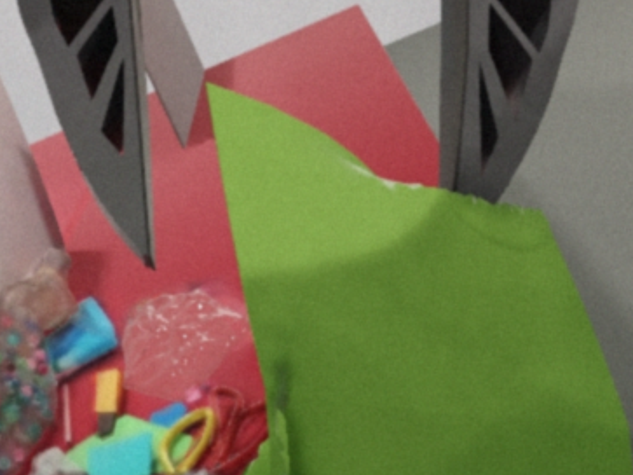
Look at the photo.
From the camera, how far is the colored beads at column 7, row 385? Answer: 1.076m
Range to the green sheet at column 374, row 388? Answer: 0.140m
How far is the green sheet at column 374, row 388 to the crumpled grey scraps at column 44, row 461? Answer: 0.899m
